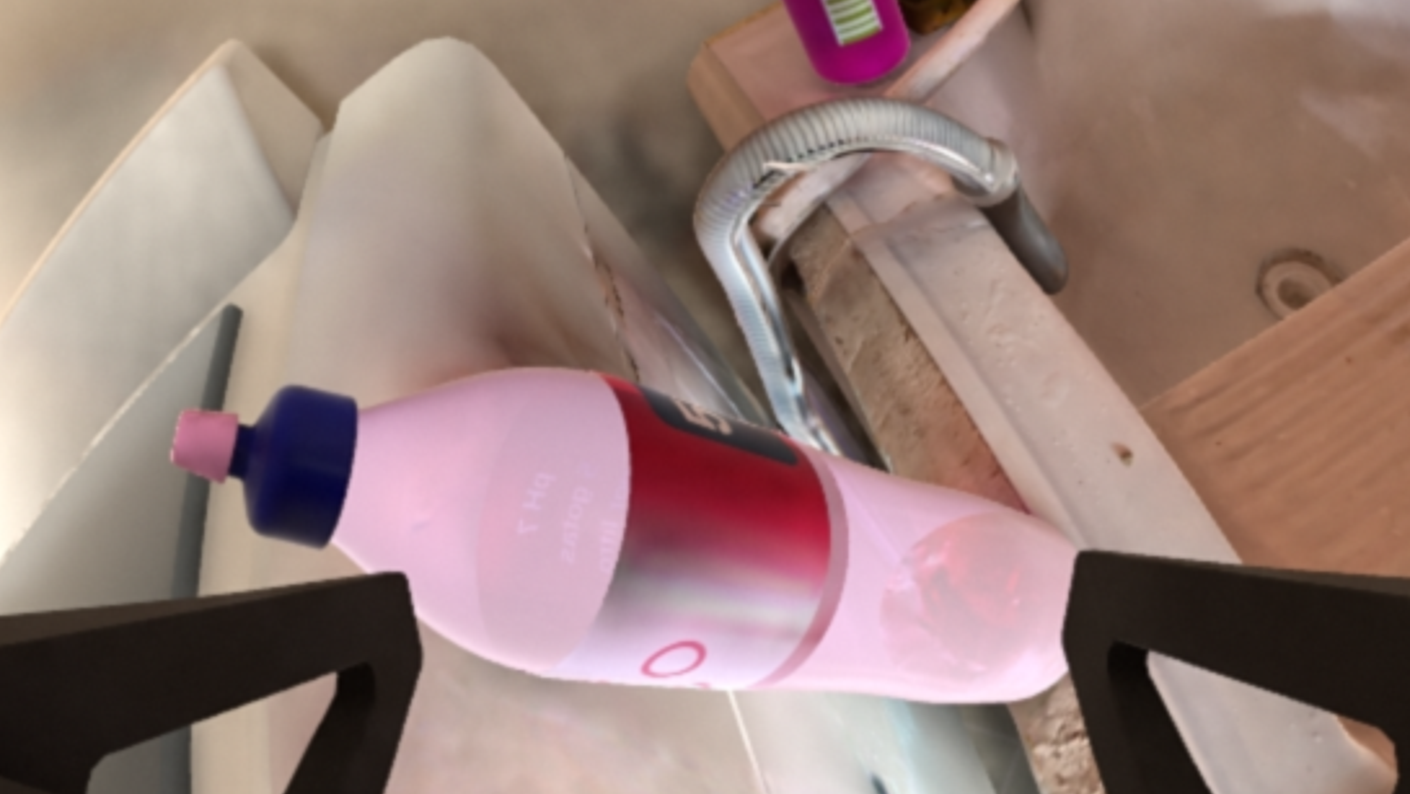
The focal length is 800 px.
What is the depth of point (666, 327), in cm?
49.5
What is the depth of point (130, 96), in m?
0.398
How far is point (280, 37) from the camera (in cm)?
42.0
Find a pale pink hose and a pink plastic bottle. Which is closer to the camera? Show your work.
Pale pink hose: at (994, 1), depth ≈ 36.3 cm
Pink plastic bottle: at (575, 554), depth ≈ 12.7 cm
Depths: 12.7 < 36.3
Closer to the camera: pink plastic bottle
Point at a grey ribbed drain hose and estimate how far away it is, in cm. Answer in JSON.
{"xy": [981, 161], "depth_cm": 33.1}
